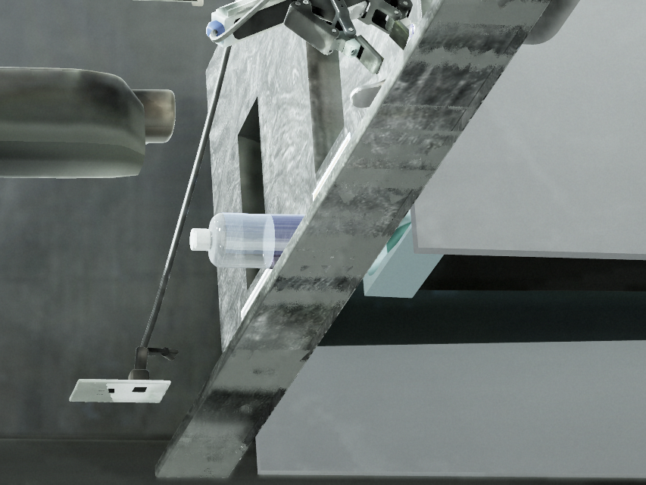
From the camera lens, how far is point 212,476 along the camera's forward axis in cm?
391.7

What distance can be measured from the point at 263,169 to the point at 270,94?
101mm

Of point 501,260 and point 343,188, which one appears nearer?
point 343,188

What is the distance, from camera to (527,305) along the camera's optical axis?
3796mm

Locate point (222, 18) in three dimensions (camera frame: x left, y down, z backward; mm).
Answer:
(104, -231, -2952)

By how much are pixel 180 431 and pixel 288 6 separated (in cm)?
89.7

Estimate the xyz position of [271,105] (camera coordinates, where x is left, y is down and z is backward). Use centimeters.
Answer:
(6.7, -17.8, -373.4)

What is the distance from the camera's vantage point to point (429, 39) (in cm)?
273.5

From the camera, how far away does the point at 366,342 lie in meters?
3.861

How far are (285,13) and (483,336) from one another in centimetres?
98.2

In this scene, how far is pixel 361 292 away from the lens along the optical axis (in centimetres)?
372.4

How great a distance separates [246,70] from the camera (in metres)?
3.885

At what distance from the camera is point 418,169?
9.781ft

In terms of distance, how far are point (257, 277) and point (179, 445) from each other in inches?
9.98

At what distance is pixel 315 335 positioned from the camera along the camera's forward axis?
3.471 meters

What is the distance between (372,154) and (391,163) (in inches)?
2.77

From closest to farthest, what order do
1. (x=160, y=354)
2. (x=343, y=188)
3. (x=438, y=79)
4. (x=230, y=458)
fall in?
(x=438, y=79)
(x=343, y=188)
(x=160, y=354)
(x=230, y=458)

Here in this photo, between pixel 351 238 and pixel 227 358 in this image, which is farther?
pixel 227 358

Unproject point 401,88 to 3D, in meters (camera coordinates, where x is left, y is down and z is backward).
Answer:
(-0.078, -0.152, -2.832)

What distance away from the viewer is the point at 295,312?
3396mm

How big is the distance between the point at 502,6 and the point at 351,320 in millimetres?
1184

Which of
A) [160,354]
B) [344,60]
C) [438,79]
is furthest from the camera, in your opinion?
[160,354]

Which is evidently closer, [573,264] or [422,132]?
[422,132]
